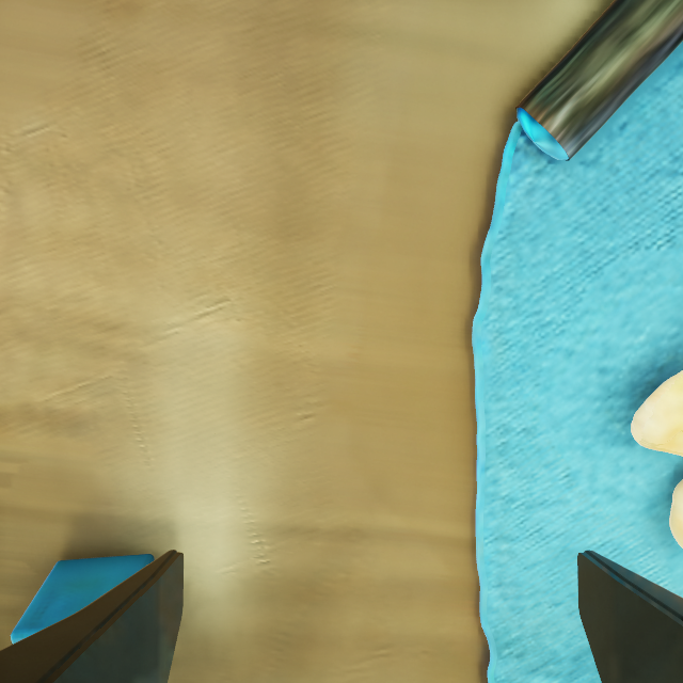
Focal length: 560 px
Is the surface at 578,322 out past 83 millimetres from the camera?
yes

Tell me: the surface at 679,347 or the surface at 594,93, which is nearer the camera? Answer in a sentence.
Between the surface at 594,93 and the surface at 679,347, the nearer to the camera turns out to be the surface at 594,93.

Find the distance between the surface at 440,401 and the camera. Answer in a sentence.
From the look of it, the surface at 440,401 is 158 millimetres from the camera.

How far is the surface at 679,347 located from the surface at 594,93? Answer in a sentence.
Between the surface at 679,347 and the surface at 594,93, the distance is 73 millimetres.

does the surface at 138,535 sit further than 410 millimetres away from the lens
no

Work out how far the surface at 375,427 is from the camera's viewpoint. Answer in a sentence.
The picture puts the surface at 375,427 at a depth of 160 millimetres.

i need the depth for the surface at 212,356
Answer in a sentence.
The surface at 212,356 sits 152 millimetres from the camera.

